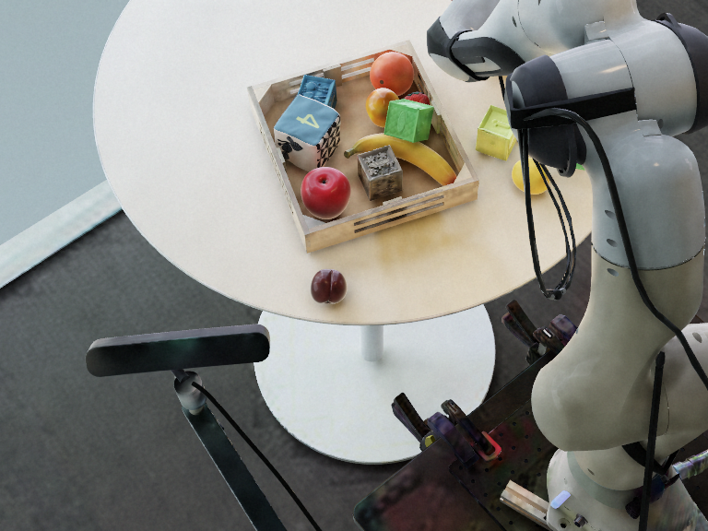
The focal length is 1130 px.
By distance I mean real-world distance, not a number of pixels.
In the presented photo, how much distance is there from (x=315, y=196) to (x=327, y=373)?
1.140 meters

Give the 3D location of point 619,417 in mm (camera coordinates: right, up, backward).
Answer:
(276, -158, -1183)

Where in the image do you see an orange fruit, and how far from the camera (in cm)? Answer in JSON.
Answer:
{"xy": [400, 71], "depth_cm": 181.6}

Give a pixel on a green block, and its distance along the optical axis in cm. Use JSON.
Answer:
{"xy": [407, 114], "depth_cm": 176.2}

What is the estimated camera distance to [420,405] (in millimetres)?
2726

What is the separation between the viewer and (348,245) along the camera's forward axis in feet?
5.694

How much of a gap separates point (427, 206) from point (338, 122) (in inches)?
7.54

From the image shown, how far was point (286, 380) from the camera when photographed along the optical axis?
2.769 metres

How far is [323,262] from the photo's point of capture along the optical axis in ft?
5.650

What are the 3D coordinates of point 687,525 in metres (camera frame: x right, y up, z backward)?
(0.422, -0.328, -1.438)

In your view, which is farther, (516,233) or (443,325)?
(443,325)

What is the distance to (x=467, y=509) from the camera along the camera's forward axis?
61.58 inches

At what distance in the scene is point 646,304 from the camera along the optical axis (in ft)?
3.572

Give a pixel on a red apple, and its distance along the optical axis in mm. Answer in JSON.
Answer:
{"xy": [322, 182], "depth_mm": 1704}

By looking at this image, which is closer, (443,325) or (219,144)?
(219,144)

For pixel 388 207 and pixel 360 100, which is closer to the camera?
pixel 388 207

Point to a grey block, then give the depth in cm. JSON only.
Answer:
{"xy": [387, 179], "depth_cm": 173.5}

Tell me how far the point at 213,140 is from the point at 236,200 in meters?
0.125

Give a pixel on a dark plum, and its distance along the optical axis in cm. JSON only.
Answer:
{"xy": [336, 289], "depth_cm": 164.5}

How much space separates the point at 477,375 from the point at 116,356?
177.7 cm

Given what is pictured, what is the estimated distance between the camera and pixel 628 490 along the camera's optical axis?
139.2 centimetres

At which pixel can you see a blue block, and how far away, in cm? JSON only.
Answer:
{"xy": [319, 128], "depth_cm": 174.5}

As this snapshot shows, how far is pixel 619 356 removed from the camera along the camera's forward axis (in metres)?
1.156
